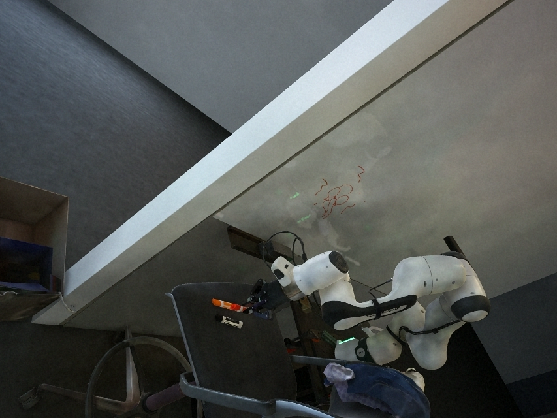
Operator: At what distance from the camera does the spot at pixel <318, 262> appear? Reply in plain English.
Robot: Depth: 36.8 inches.
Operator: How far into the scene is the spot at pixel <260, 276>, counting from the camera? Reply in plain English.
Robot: The spot at pixel <260, 276> sits about 59.5 inches away.
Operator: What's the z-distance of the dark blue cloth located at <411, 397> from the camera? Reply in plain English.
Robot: Maybe 33.5 inches.
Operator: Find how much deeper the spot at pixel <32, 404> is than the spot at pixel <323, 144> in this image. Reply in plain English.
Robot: Estimated 9.1 inches.
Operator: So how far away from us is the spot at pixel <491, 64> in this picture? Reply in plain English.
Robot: Roughly 33.8 inches from the viewpoint.
